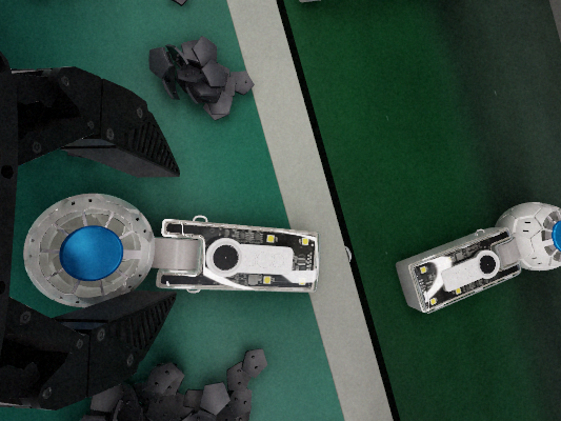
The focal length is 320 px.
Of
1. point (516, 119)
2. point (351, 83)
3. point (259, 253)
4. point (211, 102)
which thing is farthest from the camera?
point (516, 119)

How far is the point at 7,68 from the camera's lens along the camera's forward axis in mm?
69

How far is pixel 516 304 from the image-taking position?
33.1 centimetres

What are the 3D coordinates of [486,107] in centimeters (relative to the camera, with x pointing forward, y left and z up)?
(34.0, -21.8, 10.9)

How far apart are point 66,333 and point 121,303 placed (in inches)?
2.21

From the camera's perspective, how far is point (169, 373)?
0.202 m

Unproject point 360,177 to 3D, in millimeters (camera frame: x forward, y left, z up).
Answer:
(290, -72, 30)

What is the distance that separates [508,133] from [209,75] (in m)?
0.319

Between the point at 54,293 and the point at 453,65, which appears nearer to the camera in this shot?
the point at 54,293

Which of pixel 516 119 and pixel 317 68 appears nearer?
pixel 317 68

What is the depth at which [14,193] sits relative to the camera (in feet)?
0.232

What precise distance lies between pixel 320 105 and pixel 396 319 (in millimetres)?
202

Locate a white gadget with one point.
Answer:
(545,235)

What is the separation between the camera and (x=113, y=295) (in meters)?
0.174

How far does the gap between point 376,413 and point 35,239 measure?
0.891ft

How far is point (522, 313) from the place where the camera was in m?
0.333

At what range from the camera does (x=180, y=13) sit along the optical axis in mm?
242

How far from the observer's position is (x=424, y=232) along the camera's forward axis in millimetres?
305
